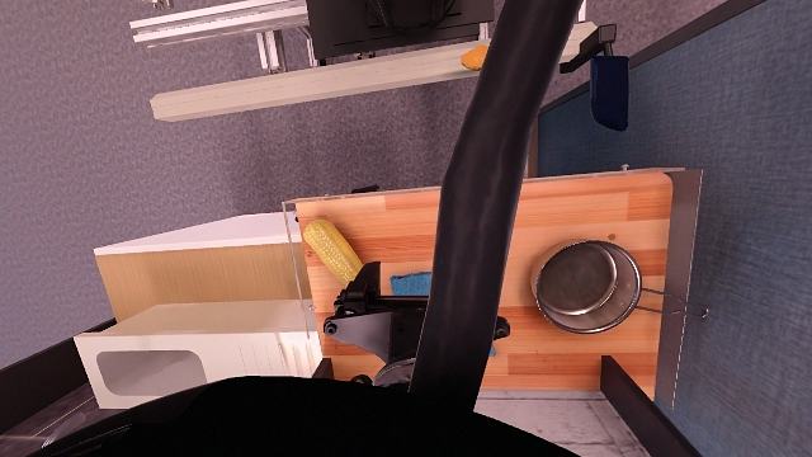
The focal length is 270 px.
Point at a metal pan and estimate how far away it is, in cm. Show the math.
Pixel: (562, 286)
Edge pixels: (612, 243), (623, 321)
Apparent size = sqrt((623 - 612)^2 + (321 - 243)^2) = 79 px
Real size ≈ 8.1 cm
Depth = focal length * real size / apparent size = 270 * 8.1 / 79 = 27.7 cm
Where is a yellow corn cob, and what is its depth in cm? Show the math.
Pixel: (321, 238)
Edge pixels: (321, 259), (345, 239)
Apparent size = sqrt((345 - 321)^2 + (259 - 239)^2) = 31 px
Real size ≈ 3.3 cm
Depth = focal length * real size / apparent size = 270 * 3.3 / 31 = 28.7 cm
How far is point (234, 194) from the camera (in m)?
0.885
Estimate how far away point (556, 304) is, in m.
0.297
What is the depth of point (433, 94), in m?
0.759
